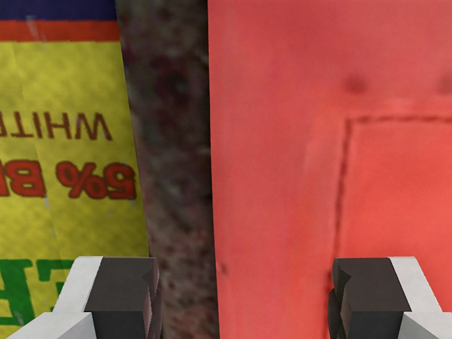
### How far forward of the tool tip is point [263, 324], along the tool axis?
1.4 centimeters

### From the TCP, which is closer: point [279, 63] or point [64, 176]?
point [279, 63]

